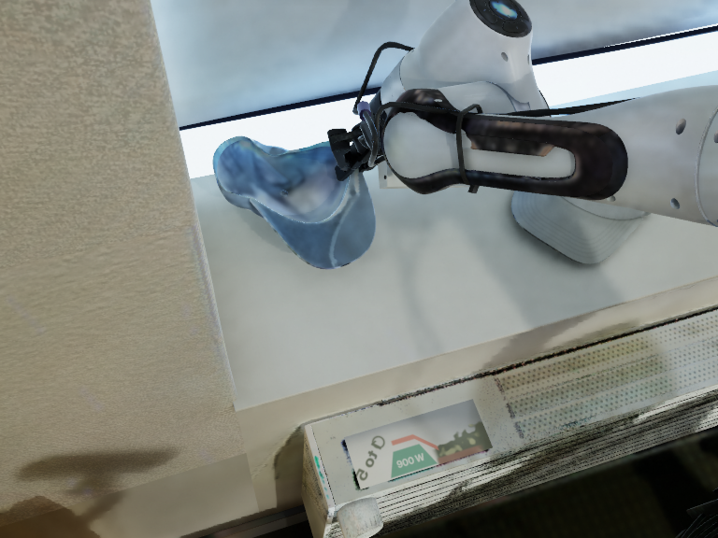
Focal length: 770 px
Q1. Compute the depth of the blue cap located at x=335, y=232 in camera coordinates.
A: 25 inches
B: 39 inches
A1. B

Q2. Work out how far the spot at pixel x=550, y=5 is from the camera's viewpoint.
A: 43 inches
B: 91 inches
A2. A

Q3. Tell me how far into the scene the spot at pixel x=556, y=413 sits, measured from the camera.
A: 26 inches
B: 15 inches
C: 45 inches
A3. C

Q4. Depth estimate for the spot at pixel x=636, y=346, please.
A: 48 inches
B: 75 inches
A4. A

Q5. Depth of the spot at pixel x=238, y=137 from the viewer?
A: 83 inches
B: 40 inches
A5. B

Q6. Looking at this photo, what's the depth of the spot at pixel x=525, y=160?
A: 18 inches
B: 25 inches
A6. B

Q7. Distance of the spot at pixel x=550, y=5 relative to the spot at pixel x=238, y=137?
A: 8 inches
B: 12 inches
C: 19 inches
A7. C

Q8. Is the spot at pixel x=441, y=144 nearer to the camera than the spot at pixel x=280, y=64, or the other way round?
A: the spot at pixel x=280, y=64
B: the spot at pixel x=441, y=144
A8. B

